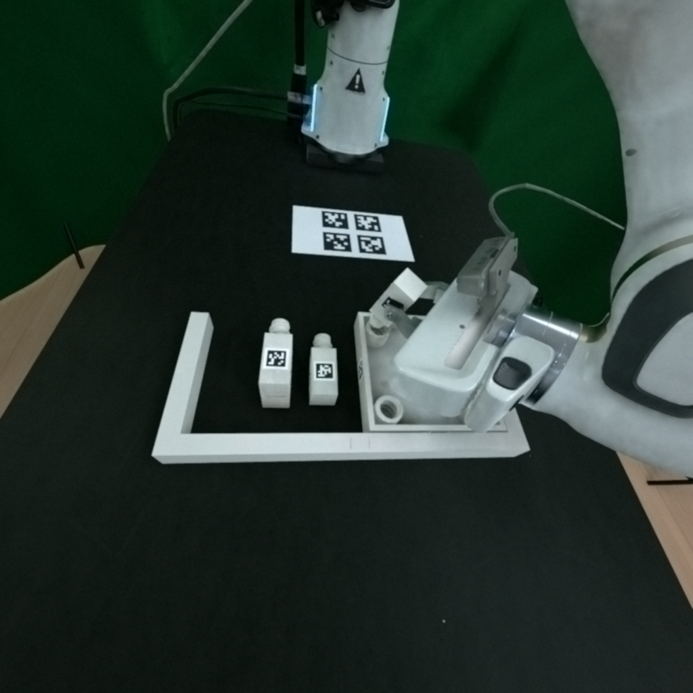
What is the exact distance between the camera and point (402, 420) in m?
0.370

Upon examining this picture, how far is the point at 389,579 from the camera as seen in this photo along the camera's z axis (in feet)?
0.948

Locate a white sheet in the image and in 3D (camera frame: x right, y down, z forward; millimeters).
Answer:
[318,229], at (-49, -205, 551)

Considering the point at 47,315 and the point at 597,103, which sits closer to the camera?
the point at 597,103

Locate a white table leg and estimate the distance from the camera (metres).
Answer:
(409, 292), 0.325 metres

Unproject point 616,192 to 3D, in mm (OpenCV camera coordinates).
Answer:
(1021, -581, 1182)

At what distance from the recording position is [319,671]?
0.249m

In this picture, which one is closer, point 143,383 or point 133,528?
point 133,528

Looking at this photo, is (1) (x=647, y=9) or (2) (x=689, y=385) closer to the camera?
(1) (x=647, y=9)

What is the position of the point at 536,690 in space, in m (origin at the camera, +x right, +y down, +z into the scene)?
(0.160, 0.289, 0.263)

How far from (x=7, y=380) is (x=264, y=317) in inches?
46.32

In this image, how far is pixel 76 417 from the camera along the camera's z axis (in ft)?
1.056

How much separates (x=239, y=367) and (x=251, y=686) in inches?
11.04

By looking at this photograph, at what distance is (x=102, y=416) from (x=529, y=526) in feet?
1.527

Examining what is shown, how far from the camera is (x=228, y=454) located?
29.8 centimetres

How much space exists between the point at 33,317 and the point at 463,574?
1577 millimetres

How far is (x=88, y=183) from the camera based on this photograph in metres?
1.186

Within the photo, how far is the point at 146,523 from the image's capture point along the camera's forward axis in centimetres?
28.3

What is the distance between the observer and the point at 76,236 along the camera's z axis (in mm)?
1316
